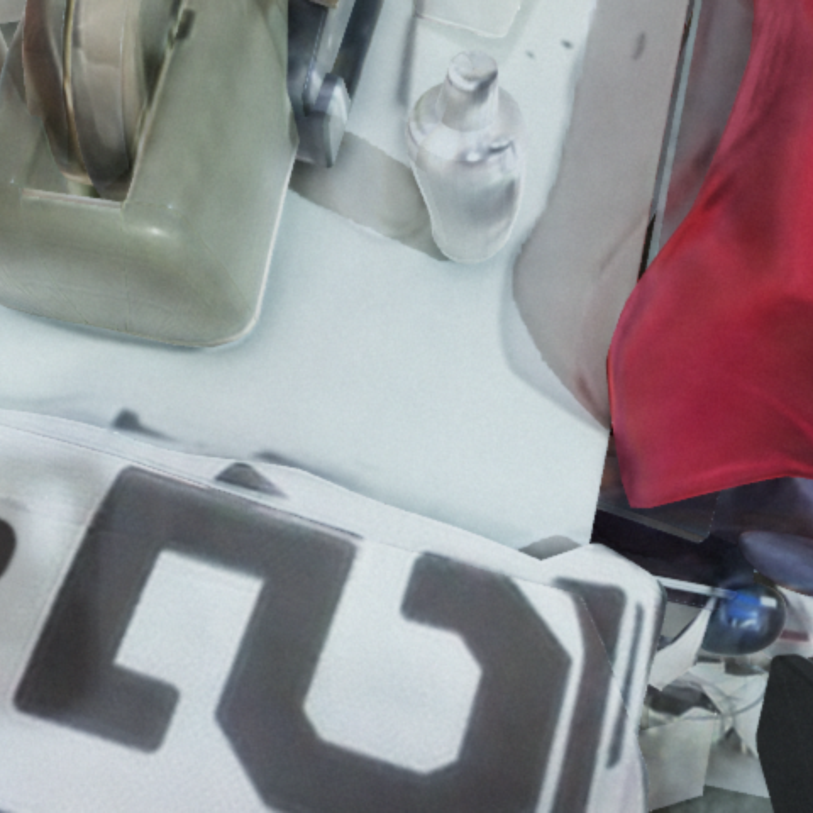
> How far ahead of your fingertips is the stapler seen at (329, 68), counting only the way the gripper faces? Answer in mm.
approx. 294 millimetres
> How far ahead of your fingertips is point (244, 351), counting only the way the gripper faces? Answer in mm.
approx. 238 millimetres
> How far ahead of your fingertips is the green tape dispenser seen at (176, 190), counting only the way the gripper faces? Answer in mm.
approx. 192 millimetres
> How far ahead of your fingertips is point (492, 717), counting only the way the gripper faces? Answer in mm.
approx. 134 millimetres
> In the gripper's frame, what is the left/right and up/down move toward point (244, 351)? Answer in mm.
left: 51 millimetres, down: 56 millimetres
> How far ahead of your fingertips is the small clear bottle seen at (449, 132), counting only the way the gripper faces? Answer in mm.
approx. 204 millimetres
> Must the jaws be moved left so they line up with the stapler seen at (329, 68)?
yes
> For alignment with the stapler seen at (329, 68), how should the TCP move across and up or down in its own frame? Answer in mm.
left: 19 millimetres, up: 35 millimetres
